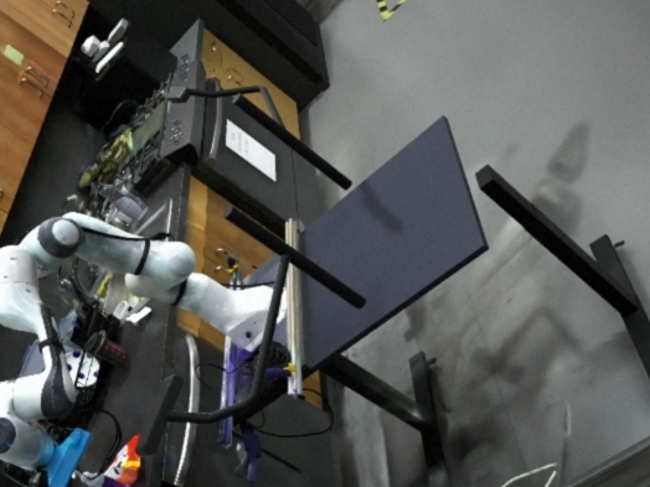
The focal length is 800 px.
* **line length the spot at (237,157) to the purple pump bottle located at (104,483):** 1.87 metres
* **the purple pump bottle located at (104,483) distance from lens:** 2.04 metres
* **the spot at (118,293) z distance from camera:** 3.23 metres
* **the spot at (82,368) depth from viewpoint:** 2.69 metres
* **the spot at (237,157) observed depth:** 3.61 metres
